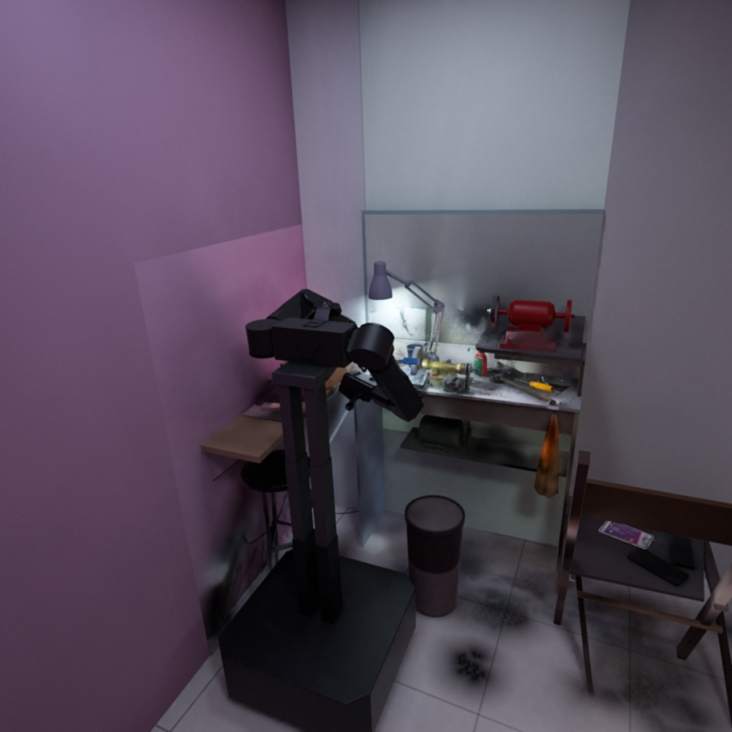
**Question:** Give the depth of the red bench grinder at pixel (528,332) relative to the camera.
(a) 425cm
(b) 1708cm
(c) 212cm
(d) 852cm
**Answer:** c

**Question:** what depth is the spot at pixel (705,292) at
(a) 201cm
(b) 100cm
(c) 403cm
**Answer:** a

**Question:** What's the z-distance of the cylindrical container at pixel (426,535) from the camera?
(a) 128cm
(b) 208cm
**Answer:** b

